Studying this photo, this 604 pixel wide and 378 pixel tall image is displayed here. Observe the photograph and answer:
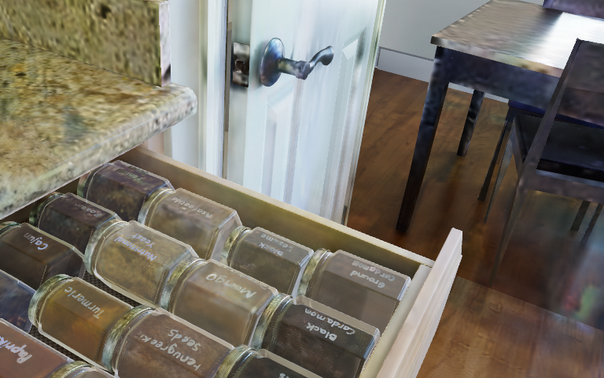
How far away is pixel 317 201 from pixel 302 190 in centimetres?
13.7

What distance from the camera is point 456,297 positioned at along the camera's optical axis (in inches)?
70.54

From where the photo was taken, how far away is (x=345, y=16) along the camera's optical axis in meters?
1.084

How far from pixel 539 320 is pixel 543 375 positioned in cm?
22.4

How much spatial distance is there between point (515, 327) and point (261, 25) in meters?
1.346

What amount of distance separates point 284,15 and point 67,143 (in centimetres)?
41.0

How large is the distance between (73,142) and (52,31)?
259 mm

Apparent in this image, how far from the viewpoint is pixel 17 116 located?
0.575m

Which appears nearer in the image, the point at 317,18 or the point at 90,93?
the point at 90,93

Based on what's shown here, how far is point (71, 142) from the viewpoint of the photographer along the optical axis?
0.543 metres

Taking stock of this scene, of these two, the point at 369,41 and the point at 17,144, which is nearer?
the point at 17,144

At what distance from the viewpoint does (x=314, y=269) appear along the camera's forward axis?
21.80 inches

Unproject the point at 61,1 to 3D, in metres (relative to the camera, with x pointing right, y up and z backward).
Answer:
(-0.300, 0.234, -0.689)

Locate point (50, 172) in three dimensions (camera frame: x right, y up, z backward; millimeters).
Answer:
(-233, 15, -513)

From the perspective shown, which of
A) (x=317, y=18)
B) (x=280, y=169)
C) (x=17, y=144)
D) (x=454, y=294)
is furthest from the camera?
(x=454, y=294)

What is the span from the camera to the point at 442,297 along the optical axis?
0.499 m

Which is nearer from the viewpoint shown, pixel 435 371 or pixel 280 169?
pixel 280 169

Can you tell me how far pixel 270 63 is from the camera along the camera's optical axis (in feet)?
2.566

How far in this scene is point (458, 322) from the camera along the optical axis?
1.695 metres

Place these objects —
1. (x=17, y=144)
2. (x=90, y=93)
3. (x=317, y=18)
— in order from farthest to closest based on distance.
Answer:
(x=317, y=18)
(x=90, y=93)
(x=17, y=144)

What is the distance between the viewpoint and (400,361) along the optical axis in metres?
0.410

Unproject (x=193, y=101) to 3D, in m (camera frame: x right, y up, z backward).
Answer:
(-0.134, 0.108, -0.684)

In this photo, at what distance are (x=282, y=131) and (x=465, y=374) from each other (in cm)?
96.3
